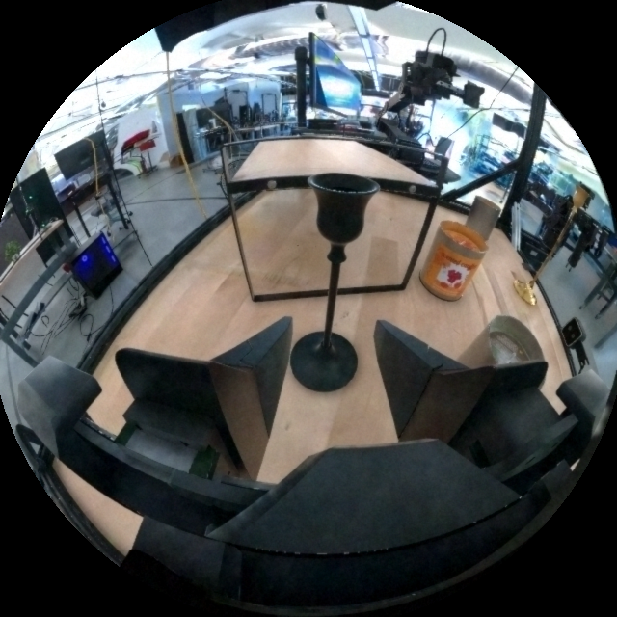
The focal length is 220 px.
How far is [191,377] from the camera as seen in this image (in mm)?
36

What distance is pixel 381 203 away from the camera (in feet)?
1.569

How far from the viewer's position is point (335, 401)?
0.189 metres

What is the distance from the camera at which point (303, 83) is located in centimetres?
59.5

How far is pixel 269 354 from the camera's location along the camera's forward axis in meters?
0.069

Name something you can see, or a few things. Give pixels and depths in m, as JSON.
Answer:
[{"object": "black candle stick holder", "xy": [336, 355], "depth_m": 0.203}, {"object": "screen", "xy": [345, 96], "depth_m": 0.861}, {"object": "orange candle", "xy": [451, 278], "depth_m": 0.242}, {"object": "gold candle stick holder", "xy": [527, 294], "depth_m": 0.272}, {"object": "stand", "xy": [274, 159], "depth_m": 0.208}]

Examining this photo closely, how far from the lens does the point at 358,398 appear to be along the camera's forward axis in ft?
0.625

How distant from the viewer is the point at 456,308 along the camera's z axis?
263 mm

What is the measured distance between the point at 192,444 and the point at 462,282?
1.027 feet

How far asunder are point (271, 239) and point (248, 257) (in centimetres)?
5.9

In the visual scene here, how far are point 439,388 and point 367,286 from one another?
23.9 cm

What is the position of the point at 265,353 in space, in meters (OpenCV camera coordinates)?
(-0.013, 0.014, 0.067)

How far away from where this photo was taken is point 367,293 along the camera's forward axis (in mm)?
278

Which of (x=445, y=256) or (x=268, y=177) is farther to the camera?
(x=445, y=256)

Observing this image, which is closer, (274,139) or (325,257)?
(274,139)

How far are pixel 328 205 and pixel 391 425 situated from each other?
18.5 cm

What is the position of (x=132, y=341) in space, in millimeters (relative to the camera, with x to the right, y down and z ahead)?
(-231, 44, 223)

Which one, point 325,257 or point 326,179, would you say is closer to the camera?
point 326,179
